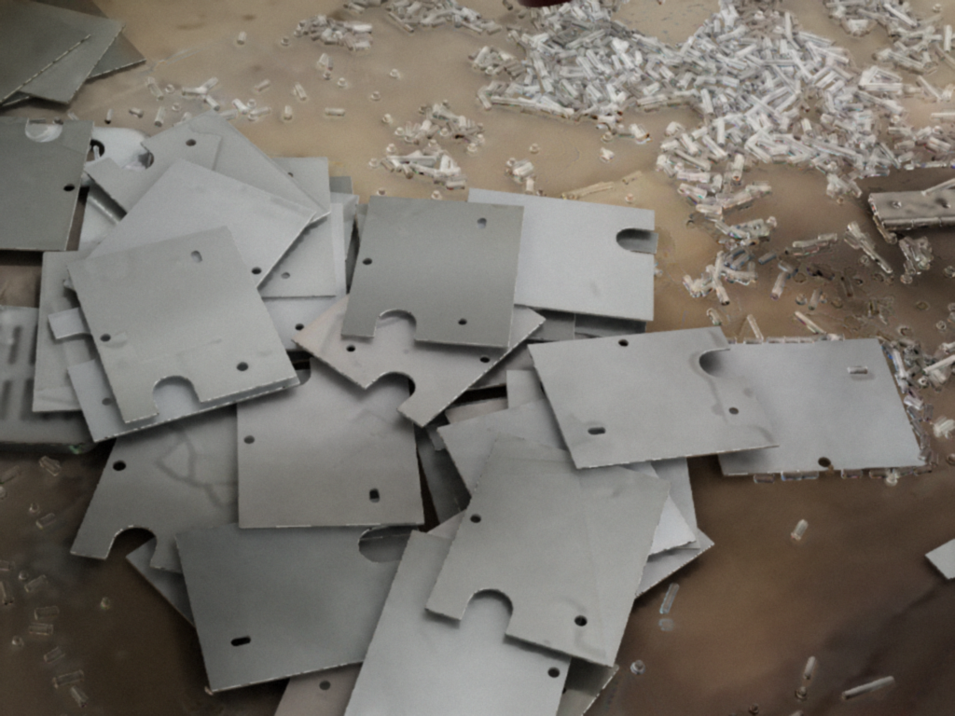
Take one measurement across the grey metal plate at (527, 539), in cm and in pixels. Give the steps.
True size ≈ 5.9 cm
Edge pixels: (461, 519), (641, 575)
Size in pixels = √((641 - 461)² + (575 - 519)²) = 189 px
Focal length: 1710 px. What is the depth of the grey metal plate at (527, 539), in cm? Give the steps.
Depth = focal length × true size / size in pixels = 1710 × 5.9 / 189 = 53.4 cm
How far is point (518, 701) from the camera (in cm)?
50.1
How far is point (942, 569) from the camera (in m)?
0.556
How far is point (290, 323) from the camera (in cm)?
60.5
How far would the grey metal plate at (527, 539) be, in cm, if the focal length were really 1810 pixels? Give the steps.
Depth = focal length × true size / size in pixels = 1810 × 5.9 / 189 = 56.5 cm
